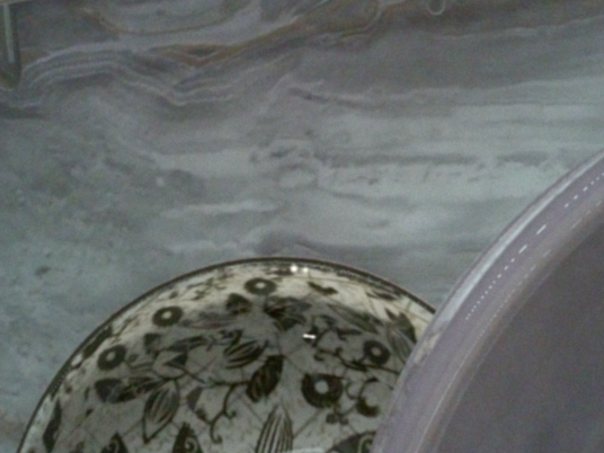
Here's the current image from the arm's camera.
Which is closer: the spot at pixel (32,342), the spot at pixel (202,307)? Reply in plain English. The spot at pixel (202,307) is nearer.
Report the depth value at the spot at pixel (584,302). Give it in inches. A rough figure will do. Reply in plain English. I'd estimate 5 inches.
I need to know if the spot at pixel (321,117) is closer than 20 inches to the camera. yes
Which one is more distant from the lens: the spot at pixel (21,352) or the spot at pixel (432,5)? Reply in plain English. The spot at pixel (21,352) is farther.
how far apart the spot at pixel (202,307) and the spot at pixel (21,352)
Give it in inches. A rough figure will do. Reply in plain English. Around 3 inches, point to point.
Tell me the distance between the camera and the spot at pixel (53,120). Give it in inches. A rough figure will do. Reply in plain English. That's 11 inches.
Kindly provide the distance between the spot at pixel (584,302) and the spot at pixel (321,117). Give it in inches. A rough figure will do. Reply in plain English. Close to 6 inches.
